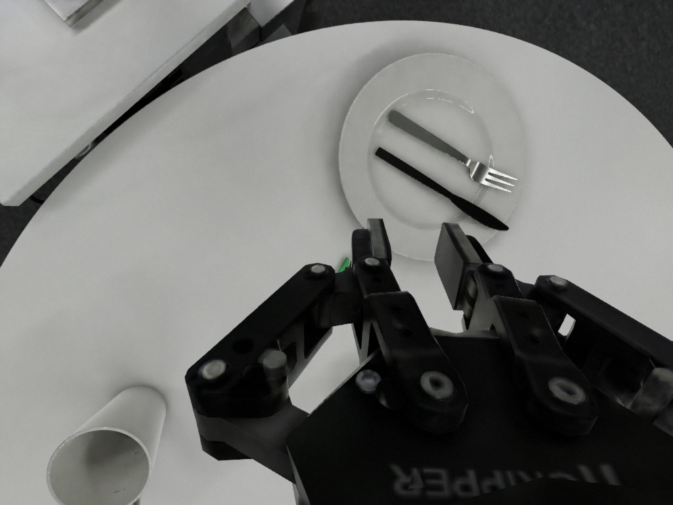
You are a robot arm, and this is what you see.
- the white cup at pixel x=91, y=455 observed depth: 15.0 inches
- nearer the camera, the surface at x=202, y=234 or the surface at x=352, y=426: The surface at x=352, y=426
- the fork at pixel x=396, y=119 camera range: 17.8 inches
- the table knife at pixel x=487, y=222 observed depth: 18.8 inches
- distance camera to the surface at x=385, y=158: 17.9 inches
